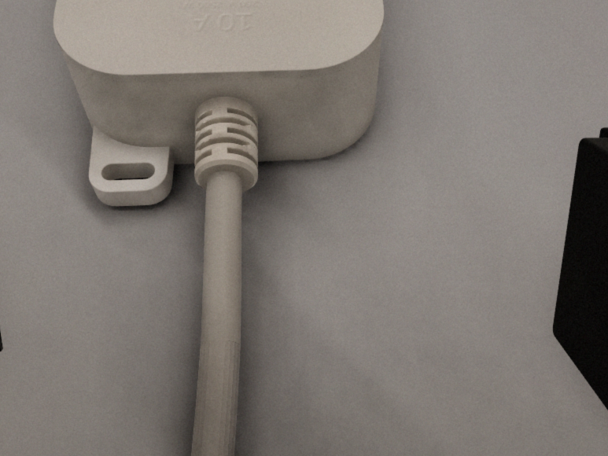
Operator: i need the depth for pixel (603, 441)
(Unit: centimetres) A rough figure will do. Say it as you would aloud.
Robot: Thirteen centimetres.
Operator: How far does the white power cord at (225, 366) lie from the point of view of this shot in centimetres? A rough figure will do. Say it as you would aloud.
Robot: Twelve centimetres.
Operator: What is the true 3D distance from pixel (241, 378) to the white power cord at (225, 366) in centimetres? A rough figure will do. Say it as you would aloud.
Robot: Two centimetres.
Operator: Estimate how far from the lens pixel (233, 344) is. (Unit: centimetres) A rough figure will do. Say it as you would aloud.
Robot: Twelve centimetres.
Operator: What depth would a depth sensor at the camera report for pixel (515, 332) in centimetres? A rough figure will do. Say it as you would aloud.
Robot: Fourteen centimetres.
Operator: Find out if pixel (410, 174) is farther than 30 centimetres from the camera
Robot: No.
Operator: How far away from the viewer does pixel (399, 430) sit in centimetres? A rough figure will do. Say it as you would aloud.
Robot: Thirteen centimetres.
